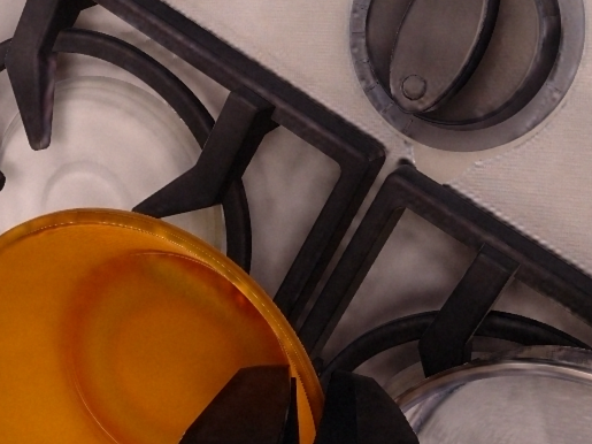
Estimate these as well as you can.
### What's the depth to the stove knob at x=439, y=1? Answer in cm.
21.7 centimeters

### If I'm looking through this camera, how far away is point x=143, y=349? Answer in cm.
19.9 centimeters

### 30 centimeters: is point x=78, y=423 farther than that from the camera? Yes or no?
no

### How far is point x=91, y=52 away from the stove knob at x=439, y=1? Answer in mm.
102 millimeters

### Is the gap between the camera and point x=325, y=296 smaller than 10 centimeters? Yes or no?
no

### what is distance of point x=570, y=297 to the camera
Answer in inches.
9.0 inches

